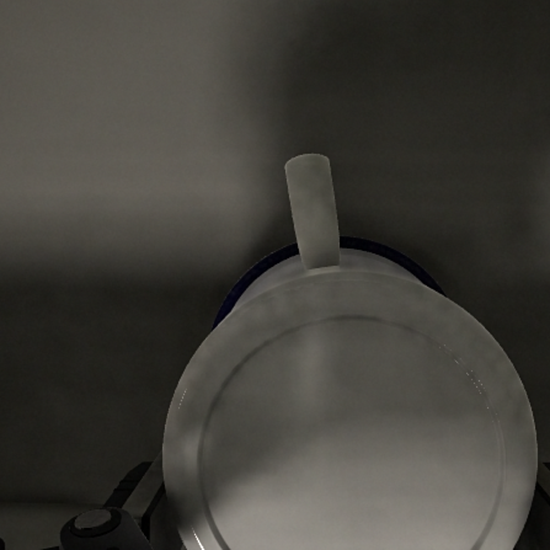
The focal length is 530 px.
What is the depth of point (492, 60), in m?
0.200
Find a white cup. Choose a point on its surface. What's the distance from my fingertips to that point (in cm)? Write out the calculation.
Where the fingertips would meet: pixel (342, 460), depth ~ 14.8 cm
White cup: pixel (409, 404), depth ~ 10.9 cm
Ahead = object depth - fingertip depth = 10.9 - 14.8 = -3.9 cm
Right of the fingertips ~ 1.2 cm
Down from the fingertips ~ -2.7 cm
Total distance = sqrt(ahead**2 + right**2 + down**2) = sqrt((-3.9)**2 + 1.2**2 + (-2.7)**2) = 4.9 cm
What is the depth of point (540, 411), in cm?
20.9
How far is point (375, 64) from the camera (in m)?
0.201
